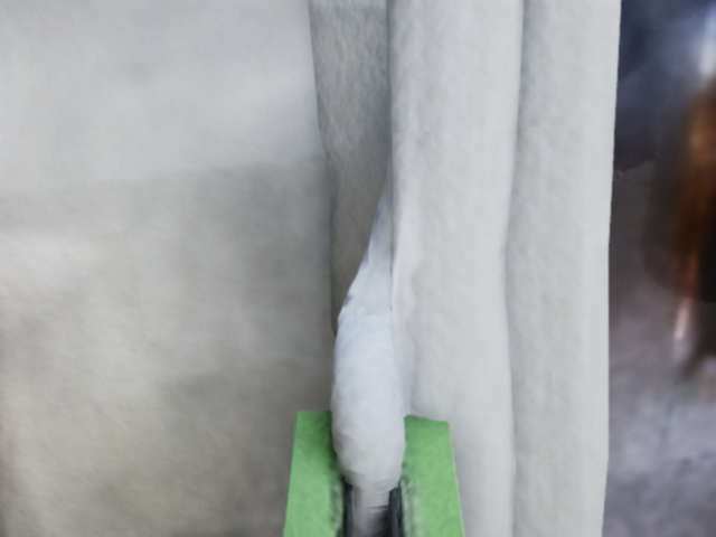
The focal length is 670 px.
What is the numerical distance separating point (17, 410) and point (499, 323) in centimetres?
12.1

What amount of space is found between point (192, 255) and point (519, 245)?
0.084 metres

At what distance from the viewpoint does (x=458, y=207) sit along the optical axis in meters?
0.088

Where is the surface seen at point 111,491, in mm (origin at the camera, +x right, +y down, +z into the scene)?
(-62, 56, 168)

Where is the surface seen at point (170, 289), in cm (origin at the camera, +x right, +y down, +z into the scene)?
(-4.2, 0.5, 15.1)

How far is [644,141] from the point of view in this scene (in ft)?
0.630

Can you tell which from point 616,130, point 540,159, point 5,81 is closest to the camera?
point 540,159

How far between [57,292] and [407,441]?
9.4 cm

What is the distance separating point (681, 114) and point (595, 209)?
0.412 ft

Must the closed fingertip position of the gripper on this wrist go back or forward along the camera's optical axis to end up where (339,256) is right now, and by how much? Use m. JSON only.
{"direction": "forward", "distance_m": 0.054}

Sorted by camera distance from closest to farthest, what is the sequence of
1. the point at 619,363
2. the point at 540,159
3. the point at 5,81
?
the point at 540,159, the point at 5,81, the point at 619,363

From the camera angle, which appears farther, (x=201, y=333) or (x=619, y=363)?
(x=619, y=363)

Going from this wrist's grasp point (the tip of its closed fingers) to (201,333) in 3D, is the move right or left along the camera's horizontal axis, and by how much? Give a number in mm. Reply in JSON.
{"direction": "left", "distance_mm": 38}

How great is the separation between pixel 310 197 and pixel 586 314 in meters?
0.077

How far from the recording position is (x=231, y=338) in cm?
15.7

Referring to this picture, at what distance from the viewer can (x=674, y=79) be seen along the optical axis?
188mm

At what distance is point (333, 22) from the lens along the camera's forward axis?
0.461ft

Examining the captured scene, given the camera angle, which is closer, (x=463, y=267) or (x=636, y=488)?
(x=463, y=267)

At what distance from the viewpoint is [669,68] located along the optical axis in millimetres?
187

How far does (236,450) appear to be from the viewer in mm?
166

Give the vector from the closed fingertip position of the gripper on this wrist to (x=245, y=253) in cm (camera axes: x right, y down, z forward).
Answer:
(-2.7, -3.4, 5.2)

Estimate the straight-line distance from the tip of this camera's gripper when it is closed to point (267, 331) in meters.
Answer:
0.065

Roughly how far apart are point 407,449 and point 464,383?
0.012 metres

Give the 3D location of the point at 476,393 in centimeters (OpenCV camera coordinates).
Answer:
(1.6, 1.7, 9.2)

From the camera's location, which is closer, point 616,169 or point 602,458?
point 602,458

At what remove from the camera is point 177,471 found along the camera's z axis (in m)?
0.167

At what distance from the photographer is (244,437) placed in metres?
0.165
